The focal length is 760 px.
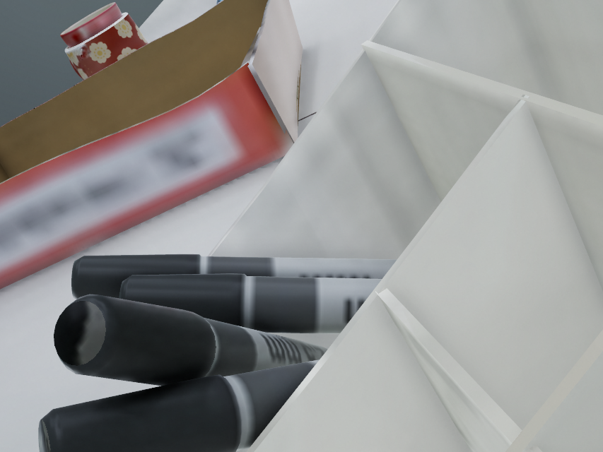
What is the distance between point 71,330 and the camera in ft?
0.520

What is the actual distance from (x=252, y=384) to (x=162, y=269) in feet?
0.266

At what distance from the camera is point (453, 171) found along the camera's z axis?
0.250m

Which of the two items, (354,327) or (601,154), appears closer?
(601,154)

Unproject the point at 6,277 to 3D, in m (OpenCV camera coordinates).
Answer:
(-0.216, 0.038, 0.555)

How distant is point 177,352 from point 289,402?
0.094ft

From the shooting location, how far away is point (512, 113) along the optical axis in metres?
0.169

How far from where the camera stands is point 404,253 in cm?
17.4

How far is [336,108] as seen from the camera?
0.265 m

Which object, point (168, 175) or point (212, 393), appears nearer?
point (212, 393)

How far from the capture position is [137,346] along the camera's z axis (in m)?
0.162

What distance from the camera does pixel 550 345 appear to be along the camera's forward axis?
19.2 centimetres

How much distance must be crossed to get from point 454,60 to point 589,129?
0.130 meters

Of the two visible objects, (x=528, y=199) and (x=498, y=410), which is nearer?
(x=498, y=410)

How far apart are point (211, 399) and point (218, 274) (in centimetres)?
7.3

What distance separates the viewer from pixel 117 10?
93.4 cm

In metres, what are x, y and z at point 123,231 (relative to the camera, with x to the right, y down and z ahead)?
(-0.124, 0.004, 0.531)

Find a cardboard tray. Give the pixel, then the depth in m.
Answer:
[195, 123], 0.488 m
